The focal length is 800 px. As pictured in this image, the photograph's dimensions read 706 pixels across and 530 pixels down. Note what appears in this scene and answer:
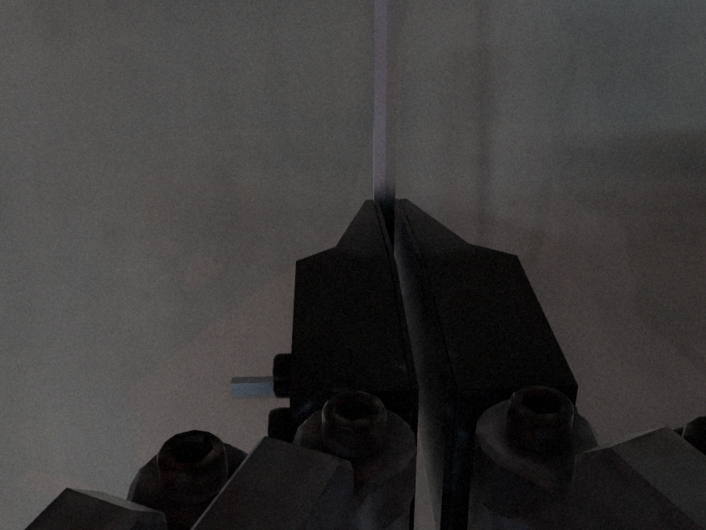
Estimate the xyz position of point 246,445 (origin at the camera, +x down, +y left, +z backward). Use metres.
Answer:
(0.051, 0.030, -0.227)

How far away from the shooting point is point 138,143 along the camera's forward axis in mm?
223

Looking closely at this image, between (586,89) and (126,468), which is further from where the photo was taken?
(126,468)

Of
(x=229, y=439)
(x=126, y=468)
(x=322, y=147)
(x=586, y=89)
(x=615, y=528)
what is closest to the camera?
(x=615, y=528)

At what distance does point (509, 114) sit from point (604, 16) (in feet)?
0.088

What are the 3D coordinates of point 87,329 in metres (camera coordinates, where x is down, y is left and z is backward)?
(0.020, 0.082, -0.247)

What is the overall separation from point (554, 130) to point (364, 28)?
50mm

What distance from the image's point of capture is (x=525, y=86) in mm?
172

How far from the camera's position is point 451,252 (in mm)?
98

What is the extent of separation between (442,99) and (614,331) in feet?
0.207

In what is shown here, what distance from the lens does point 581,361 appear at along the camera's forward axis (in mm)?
178

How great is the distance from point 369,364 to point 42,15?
0.196 metres

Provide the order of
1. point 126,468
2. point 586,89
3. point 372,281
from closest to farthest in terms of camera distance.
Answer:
point 372,281
point 586,89
point 126,468

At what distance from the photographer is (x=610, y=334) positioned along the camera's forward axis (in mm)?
174

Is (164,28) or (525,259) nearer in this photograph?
(525,259)

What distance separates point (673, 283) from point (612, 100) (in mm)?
39

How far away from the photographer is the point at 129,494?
2.40 inches

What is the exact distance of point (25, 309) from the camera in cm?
25.8

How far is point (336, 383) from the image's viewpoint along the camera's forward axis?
0.245 feet

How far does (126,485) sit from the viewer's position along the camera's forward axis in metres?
0.252

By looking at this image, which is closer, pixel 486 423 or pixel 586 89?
pixel 486 423

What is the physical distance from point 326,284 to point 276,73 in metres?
0.120

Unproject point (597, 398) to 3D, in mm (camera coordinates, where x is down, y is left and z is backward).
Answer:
(29, -54, -178)
